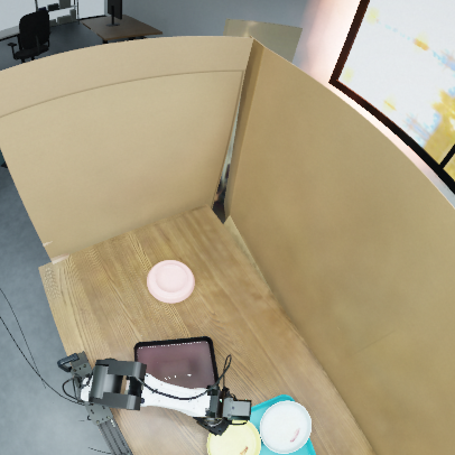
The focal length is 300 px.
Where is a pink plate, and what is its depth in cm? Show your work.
Pixel: (165, 287)
Edge pixels: (154, 265), (187, 298)
Size in pixels = sqrt((187 - 154)**2 + (298 - 265)**2) = 47 px
Real size ~ 17.8 cm
Distance = focal length * real size / size in pixels = 300 * 17.8 / 47 = 113.6 cm
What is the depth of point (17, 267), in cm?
186.9
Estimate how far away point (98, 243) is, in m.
1.185
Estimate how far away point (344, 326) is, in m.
0.844
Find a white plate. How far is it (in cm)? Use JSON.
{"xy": [277, 423], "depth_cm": 89.1}
